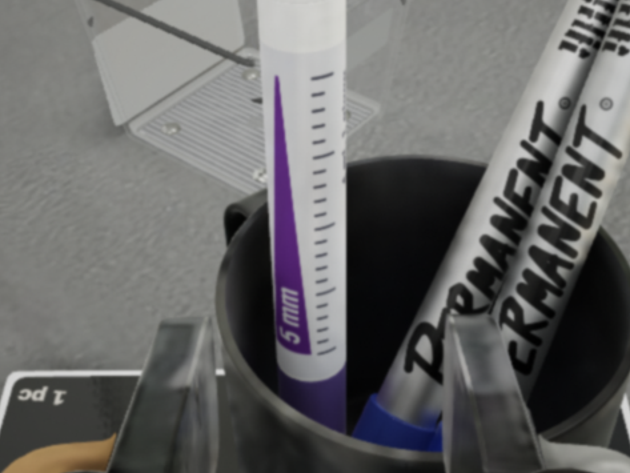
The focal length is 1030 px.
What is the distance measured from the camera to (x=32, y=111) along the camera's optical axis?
0.456 metres

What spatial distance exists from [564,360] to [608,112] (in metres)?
0.065

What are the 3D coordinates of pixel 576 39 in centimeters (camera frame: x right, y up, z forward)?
(5.3, 4.0, 20.5)

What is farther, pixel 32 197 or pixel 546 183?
pixel 32 197

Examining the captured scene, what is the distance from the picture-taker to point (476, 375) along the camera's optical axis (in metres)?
0.120

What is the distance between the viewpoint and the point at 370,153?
42.9 centimetres

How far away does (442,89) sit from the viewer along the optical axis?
0.464m

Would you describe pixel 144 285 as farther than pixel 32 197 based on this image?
No

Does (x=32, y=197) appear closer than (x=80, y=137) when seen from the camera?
Yes

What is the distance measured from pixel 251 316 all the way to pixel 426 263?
0.049 m

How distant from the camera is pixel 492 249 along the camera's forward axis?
21.2cm

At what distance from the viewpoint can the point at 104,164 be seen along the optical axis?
42.8 centimetres

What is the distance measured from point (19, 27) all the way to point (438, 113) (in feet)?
0.705

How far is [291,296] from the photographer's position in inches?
8.10

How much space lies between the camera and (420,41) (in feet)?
1.616

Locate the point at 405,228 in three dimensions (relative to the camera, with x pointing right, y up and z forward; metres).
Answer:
(0.021, 0.002, 0.241)

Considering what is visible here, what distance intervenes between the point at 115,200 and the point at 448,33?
188 millimetres
